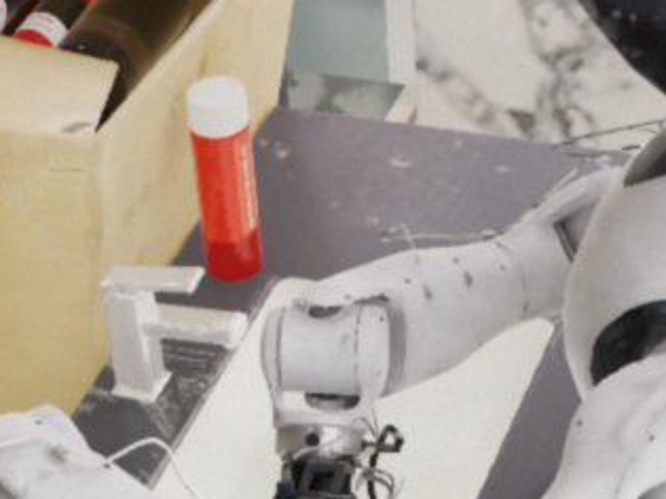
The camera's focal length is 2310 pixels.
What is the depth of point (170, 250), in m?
2.455
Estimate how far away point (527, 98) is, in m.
3.014
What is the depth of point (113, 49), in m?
2.490
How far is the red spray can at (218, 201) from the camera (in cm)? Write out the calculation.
Physical size ≈ 5.8 cm
Edge pixels: (199, 204), (255, 198)
Size in the image = √((255 - 199)² + (204 - 198)²) = 56 px
Depth = focal length · physical size / size in the image = 2310 · 5.8 / 56 = 239.2 cm
